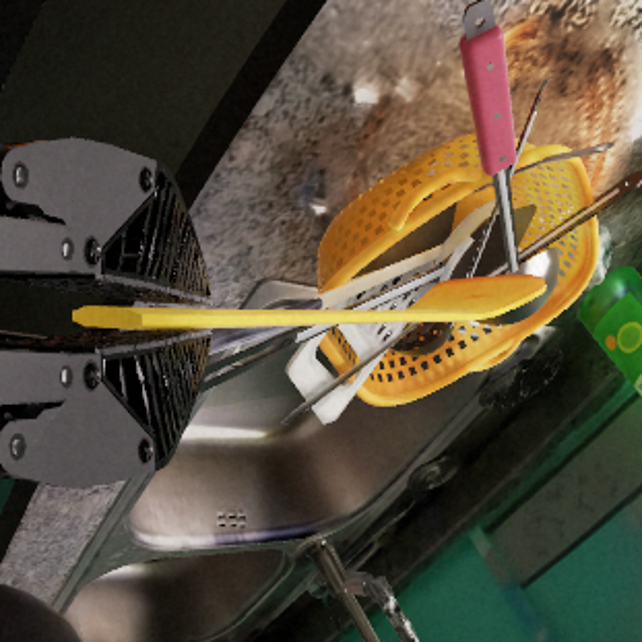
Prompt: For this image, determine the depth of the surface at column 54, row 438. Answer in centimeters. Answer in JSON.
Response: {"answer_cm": 12.5}

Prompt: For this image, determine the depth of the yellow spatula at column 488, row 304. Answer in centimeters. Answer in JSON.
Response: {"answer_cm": 37.4}

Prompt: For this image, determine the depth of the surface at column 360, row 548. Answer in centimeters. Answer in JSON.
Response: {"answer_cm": 111.9}

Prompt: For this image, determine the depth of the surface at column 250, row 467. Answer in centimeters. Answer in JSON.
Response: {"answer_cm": 104.3}

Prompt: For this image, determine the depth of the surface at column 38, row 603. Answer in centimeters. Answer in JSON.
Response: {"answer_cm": 33.5}

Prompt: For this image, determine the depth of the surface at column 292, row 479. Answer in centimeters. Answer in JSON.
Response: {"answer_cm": 106.0}

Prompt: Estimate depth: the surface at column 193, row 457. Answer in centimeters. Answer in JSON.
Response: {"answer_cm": 99.6}

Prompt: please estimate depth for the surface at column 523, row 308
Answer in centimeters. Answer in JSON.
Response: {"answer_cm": 58.9}

